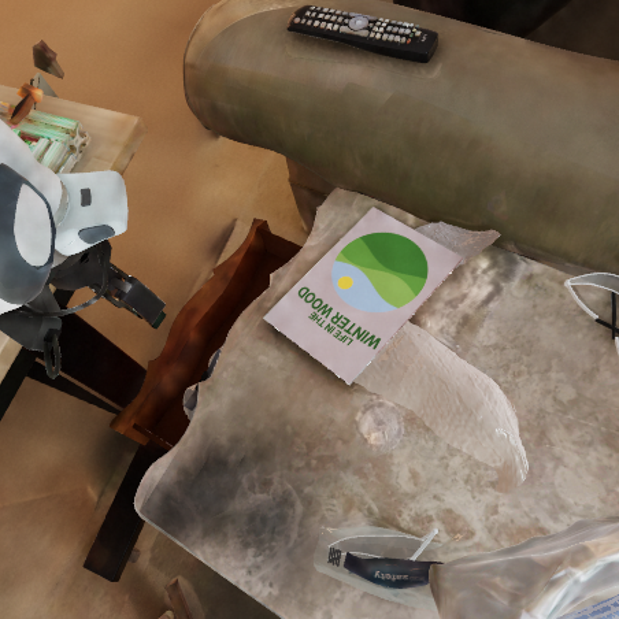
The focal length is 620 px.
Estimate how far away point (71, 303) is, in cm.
157.0
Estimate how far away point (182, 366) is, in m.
1.025
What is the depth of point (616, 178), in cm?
69.4
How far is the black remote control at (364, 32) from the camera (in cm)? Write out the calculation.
True size ≈ 21.0 cm
Edges: (288, 18), (436, 47)
Apparent size = √((436 - 288)² + (47 - 18)²) = 151 px
Distance = focal length · true size / apparent size = 620 · 21.0 / 151 = 86.2 cm
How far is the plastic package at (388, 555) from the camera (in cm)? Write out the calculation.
True size ≈ 7.5 cm
Edges: (388, 599), (389, 529)
Apparent size = √((389 - 388)² + (599 - 529)²) = 70 px
Distance = focal length · true size / apparent size = 620 · 7.5 / 70 = 66.4 cm
